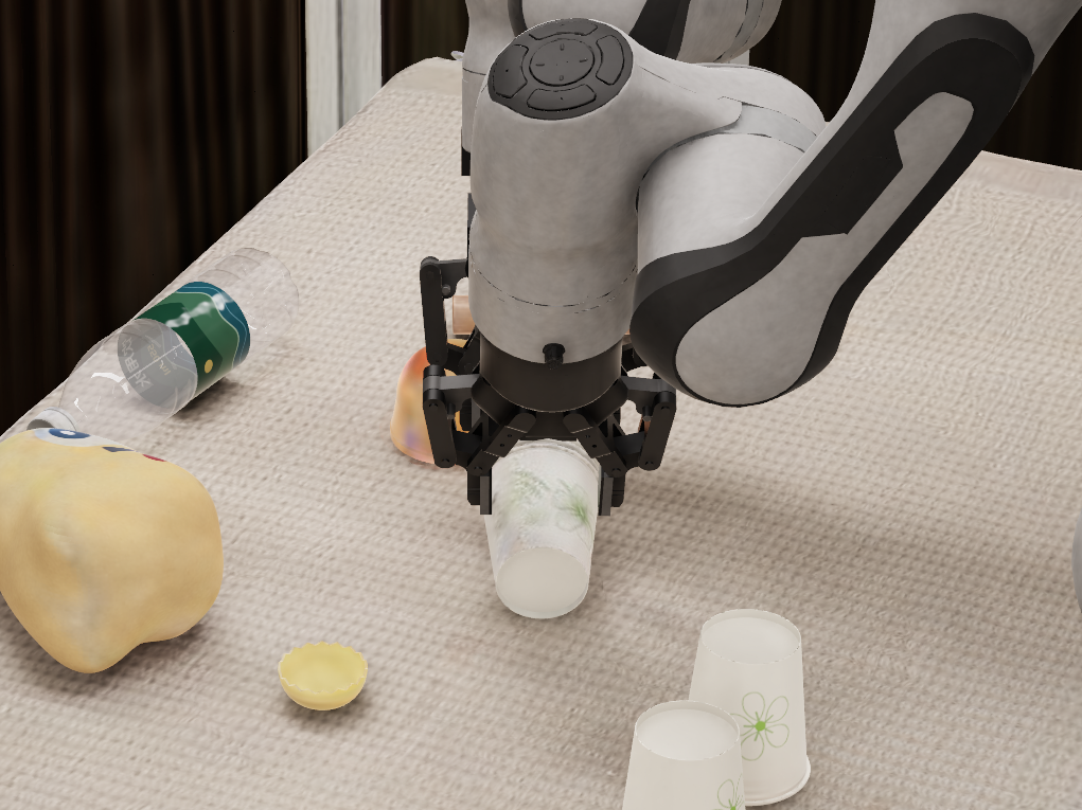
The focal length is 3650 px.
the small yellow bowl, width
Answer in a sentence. Side to side, the width of the small yellow bowl is about 0.05 m.
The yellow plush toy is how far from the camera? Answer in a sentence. The picture puts the yellow plush toy at a depth of 1.96 m.
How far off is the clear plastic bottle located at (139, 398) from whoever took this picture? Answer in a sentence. The camera is separated from the clear plastic bottle located at (139, 398) by 2.17 m.
